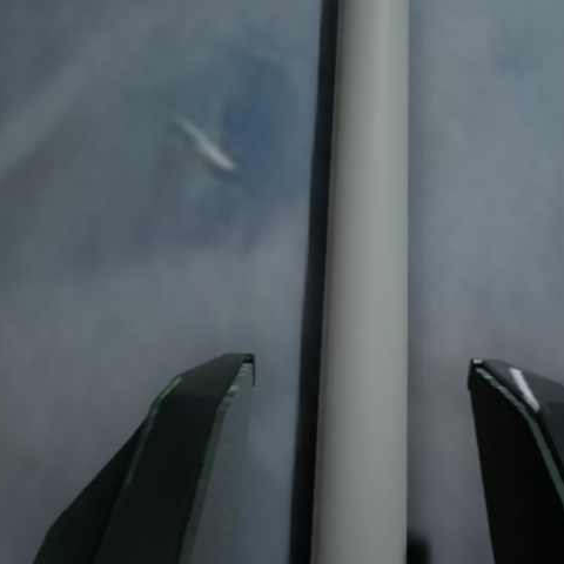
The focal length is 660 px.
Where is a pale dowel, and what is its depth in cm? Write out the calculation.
Pixel: (355, 282)
Edge pixels: (324, 281), (407, 282)
Size in pixels = √((407 - 324)² + (282 - 281)²) = 83 px
True size ≈ 1.6 cm
Distance from the camera = focal length · true size / size in pixels = 660 · 1.6 / 83 = 12.7 cm
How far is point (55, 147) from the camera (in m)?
0.143
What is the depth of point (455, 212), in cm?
14.3
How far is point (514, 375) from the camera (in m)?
0.095
